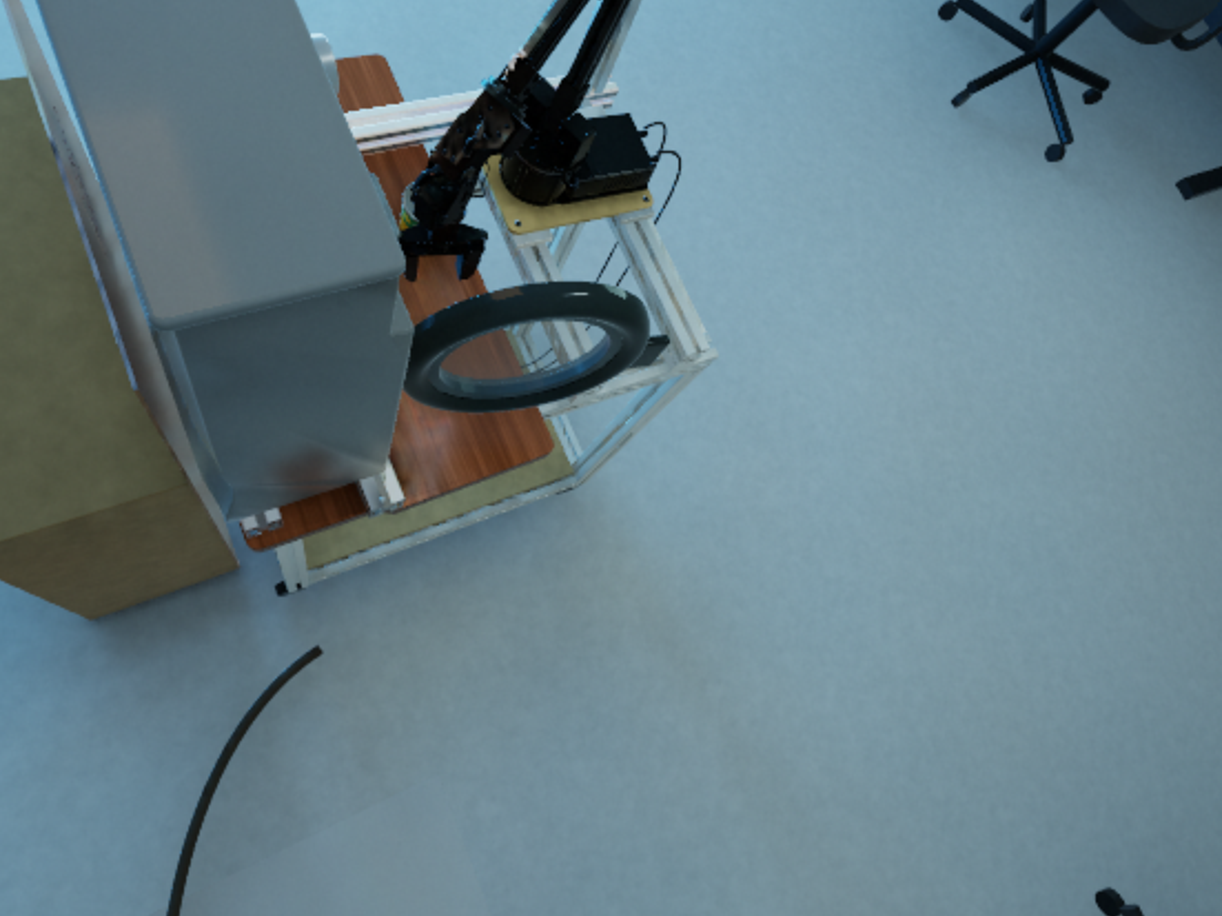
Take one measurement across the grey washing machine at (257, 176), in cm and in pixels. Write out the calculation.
Real size ~ 14.2 cm
Edges: (115, 226), (356, 142)
Size in pixels = sqrt((356 - 115)**2 + (226 - 142)**2) = 255 px
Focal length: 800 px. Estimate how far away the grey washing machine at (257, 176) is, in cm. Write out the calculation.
Depth = focal length * real size / size in pixels = 800 * 14.2 / 255 = 44.5 cm
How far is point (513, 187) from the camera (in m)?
1.00
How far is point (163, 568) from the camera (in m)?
1.31
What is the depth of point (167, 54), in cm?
47.0
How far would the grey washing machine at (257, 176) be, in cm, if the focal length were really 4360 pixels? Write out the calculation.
Depth = focal length * real size / size in pixels = 4360 * 14.2 / 255 = 242.8 cm
